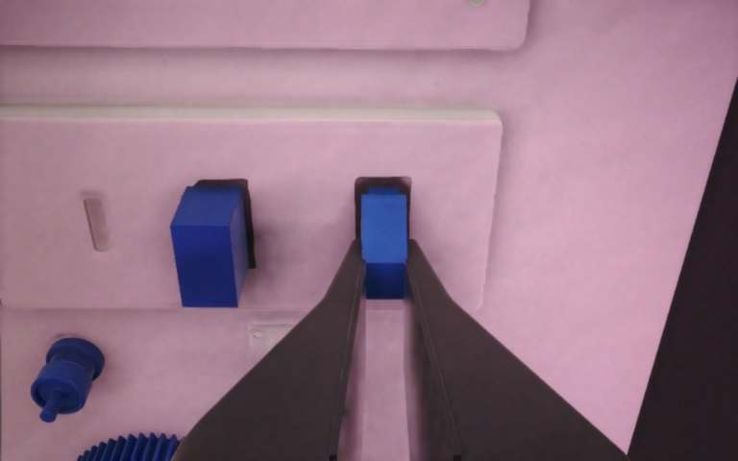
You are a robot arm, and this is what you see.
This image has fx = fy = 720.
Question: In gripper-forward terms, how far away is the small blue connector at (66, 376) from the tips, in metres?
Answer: 0.010

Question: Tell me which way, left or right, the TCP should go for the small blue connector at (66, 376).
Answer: left

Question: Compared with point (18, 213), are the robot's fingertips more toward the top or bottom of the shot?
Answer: bottom

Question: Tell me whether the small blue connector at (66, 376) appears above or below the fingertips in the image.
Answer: below

